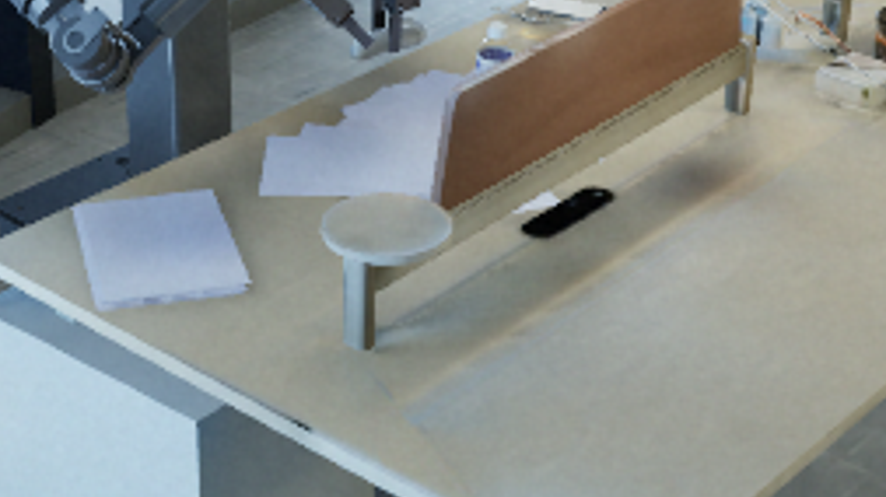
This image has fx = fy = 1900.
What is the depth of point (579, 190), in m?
3.019
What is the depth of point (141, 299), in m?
2.706
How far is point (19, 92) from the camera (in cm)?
489.8
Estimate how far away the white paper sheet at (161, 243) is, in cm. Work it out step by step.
True size: about 20.9 cm
Endpoints: (91, 253), (230, 235)
Apparent size = sqrt((230 - 91)^2 + (253 - 235)^2) = 140 px
Depth = focal length * true size / apparent size = 1900 * 20.9 / 140 = 283.6 cm
